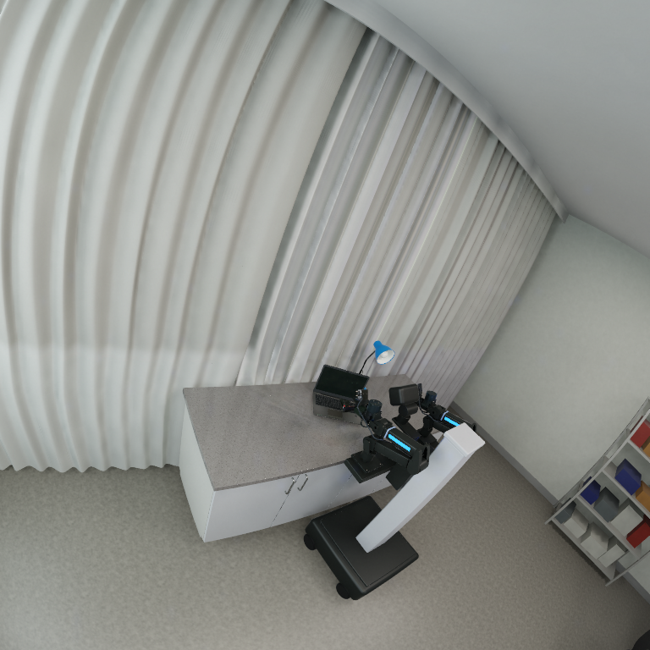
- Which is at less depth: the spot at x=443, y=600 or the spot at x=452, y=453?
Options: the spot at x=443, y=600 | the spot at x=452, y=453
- the spot at x=452, y=453
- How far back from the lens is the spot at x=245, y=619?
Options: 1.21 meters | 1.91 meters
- 1.21 meters
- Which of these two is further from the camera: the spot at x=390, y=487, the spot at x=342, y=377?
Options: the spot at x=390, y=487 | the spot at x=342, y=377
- the spot at x=390, y=487
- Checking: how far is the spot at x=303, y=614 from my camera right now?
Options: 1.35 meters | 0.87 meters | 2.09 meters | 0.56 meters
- 1.35 meters
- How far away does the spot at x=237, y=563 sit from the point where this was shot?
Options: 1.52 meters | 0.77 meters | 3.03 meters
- 1.52 meters
